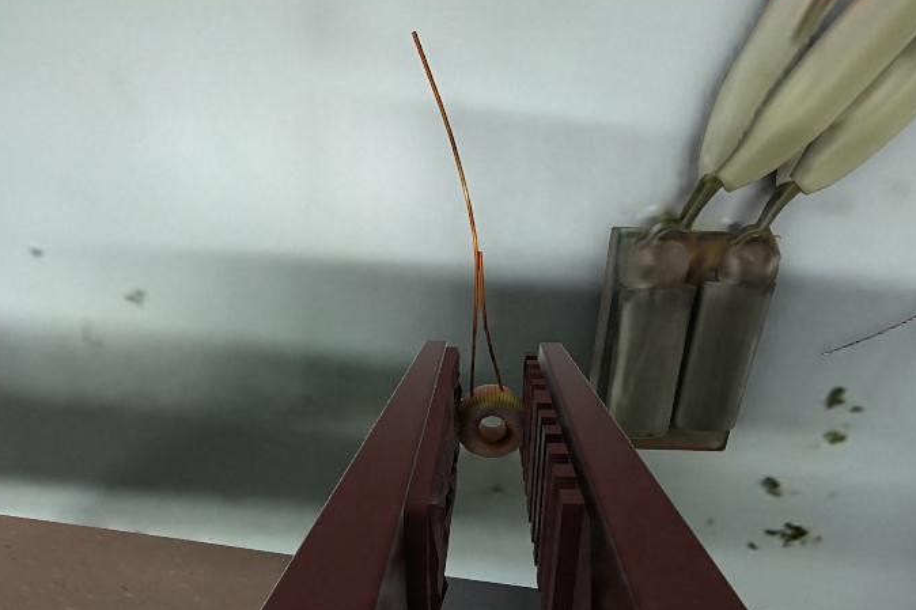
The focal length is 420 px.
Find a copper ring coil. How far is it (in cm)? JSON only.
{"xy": [491, 443], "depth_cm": 7.6}
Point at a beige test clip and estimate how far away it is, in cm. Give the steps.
Position in the image: (768, 127)
Edges: (755, 21), (845, 110)
Size in pixels = sqrt((845 - 755)^2 + (110 - 21)^2) = 127 px
Actual size ≈ 2.9 cm
Depth = focal length * actual size / size in pixels = 420 * 2.9 / 127 = 9.6 cm
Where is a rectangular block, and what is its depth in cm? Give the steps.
Position in the image: (673, 356)
Edges: (666, 449), (698, 229)
Size in pixels = sqrt((698 - 666)^2 + (449 - 229)^2) = 222 px
Actual size ≈ 6.5 cm
Depth = focal length * actual size / size in pixels = 420 * 6.5 / 222 = 12.3 cm
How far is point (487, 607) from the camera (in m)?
0.372
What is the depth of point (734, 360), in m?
0.116
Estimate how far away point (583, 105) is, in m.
0.108
